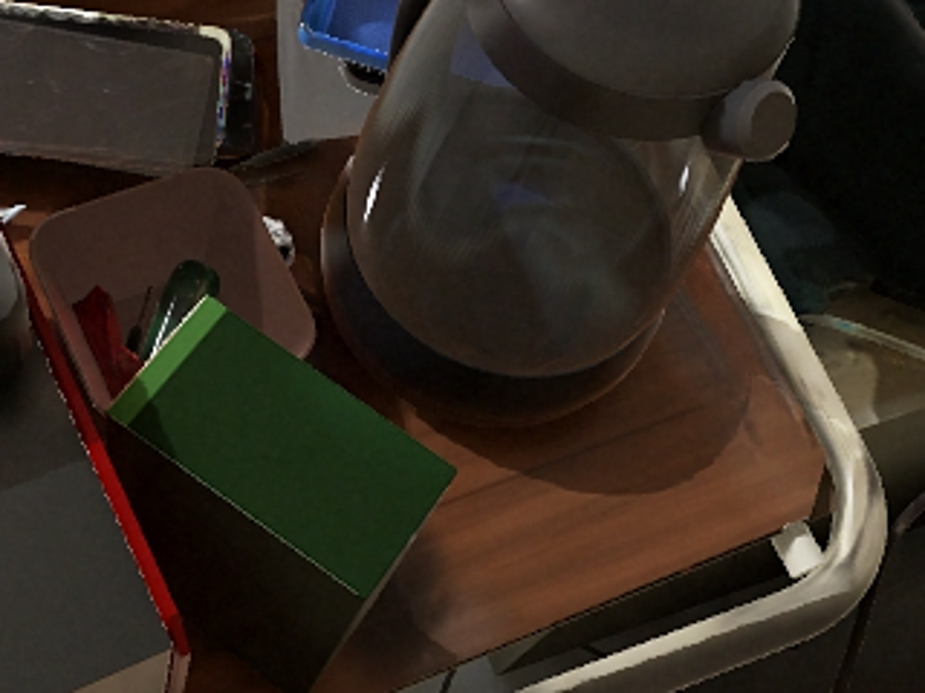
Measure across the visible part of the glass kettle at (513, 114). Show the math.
Real size ≈ 13.5 cm
Opposite edges: (384, 73), (733, 184)
Size in pixels = √((733 − 384)² + (184 − 73)²) = 366 px
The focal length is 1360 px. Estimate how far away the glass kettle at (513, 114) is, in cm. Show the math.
Depth = focal length × real size ÷ size in pixels = 1360 × 13.5 ÷ 366 = 50.2 cm
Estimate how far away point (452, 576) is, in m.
0.58
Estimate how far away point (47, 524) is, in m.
0.39
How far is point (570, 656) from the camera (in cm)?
133.9
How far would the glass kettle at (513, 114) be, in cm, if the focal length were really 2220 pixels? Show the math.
Depth = focal length × real size ÷ size in pixels = 2220 × 13.5 ÷ 366 = 81.9 cm
